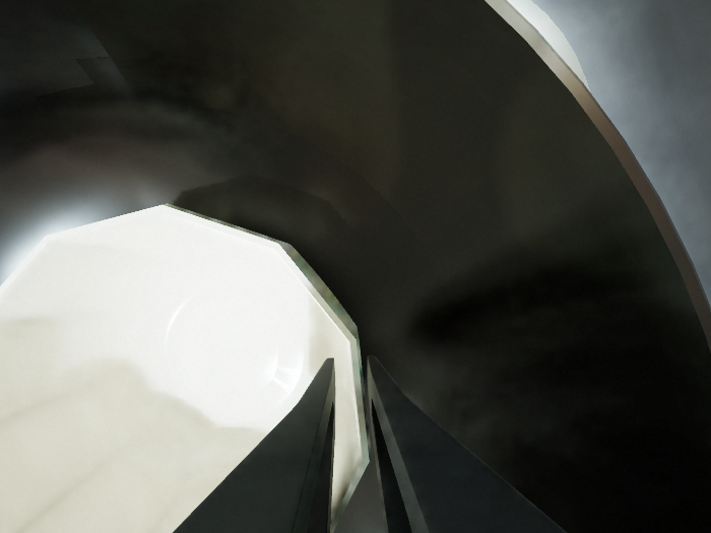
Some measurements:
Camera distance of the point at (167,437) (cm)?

12.3 cm

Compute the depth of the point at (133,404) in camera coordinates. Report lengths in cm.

12.0 cm

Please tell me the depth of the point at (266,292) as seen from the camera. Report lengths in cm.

12.7 cm

